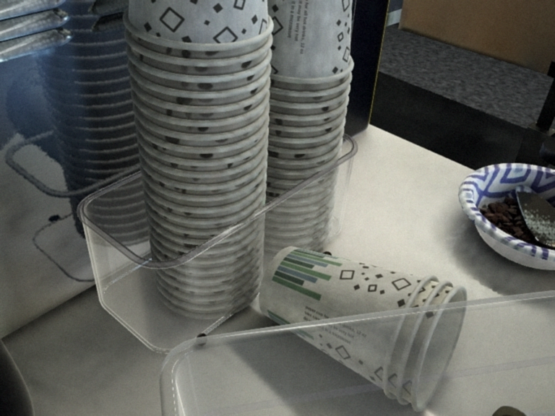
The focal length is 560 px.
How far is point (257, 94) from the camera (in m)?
0.351
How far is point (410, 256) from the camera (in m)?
0.523
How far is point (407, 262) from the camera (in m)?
0.516
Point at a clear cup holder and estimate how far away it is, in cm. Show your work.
Position in the image: (119, 226)
Endpoints: (94, 277), (343, 213)
Size in pixels = sqrt((343 - 94)^2 + (277 - 213)^2) = 257 px
Physical size ≈ 22.4 cm
Depth = focal length * physical size / size in pixels = 560 * 22.4 / 257 = 48.8 cm
